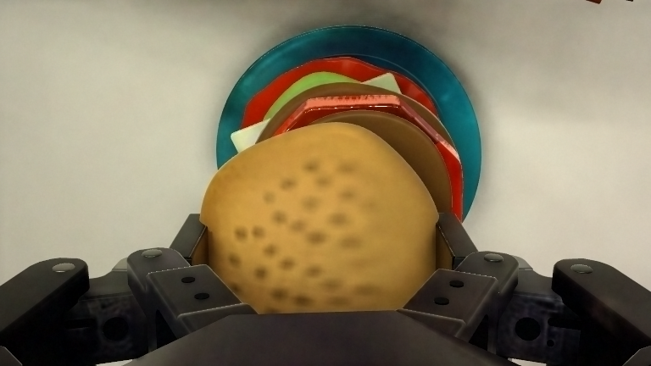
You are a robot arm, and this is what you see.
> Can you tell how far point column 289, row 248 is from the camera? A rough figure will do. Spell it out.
eighteen centimetres
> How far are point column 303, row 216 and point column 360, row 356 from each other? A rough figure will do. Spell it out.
eleven centimetres
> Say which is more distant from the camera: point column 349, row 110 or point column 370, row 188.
point column 349, row 110
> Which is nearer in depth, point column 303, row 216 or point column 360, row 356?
point column 360, row 356
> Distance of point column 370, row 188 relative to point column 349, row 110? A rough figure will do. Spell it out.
four centimetres
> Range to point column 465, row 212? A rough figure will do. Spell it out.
twenty-six centimetres
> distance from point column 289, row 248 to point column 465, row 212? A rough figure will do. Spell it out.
eleven centimetres
